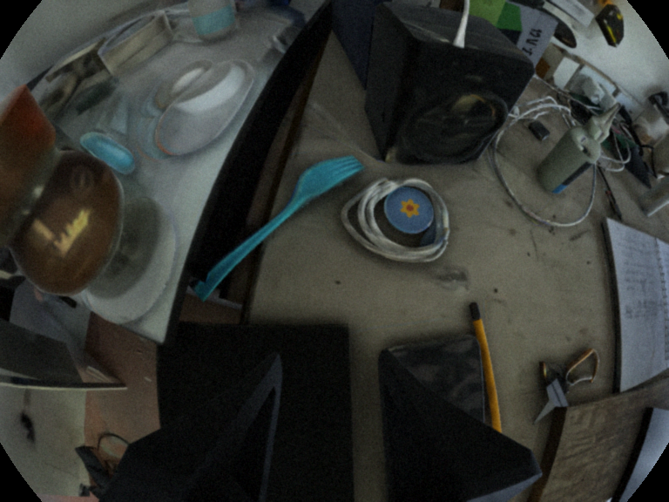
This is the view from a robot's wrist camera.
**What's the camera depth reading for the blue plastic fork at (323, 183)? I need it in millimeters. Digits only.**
212

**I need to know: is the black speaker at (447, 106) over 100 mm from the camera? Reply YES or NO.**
YES

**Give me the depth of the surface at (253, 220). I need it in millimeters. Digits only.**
238

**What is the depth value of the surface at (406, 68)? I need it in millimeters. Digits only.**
140

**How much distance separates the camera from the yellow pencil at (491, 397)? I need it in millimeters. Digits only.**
163

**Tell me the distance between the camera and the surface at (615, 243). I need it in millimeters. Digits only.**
202

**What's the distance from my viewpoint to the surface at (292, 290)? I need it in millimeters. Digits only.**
199

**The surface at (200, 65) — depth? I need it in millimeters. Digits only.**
180

